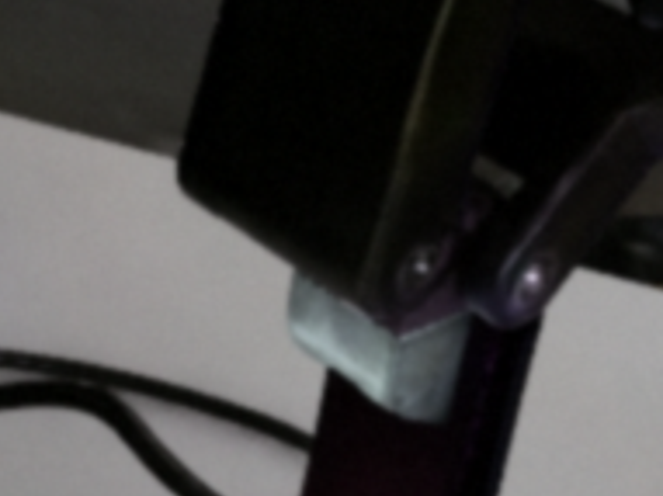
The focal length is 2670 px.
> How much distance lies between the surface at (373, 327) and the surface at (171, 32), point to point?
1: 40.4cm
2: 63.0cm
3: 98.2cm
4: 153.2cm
4
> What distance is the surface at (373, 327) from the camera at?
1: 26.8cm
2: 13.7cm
1
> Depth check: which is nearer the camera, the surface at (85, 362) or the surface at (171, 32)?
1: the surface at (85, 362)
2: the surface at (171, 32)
1
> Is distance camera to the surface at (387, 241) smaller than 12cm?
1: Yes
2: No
2
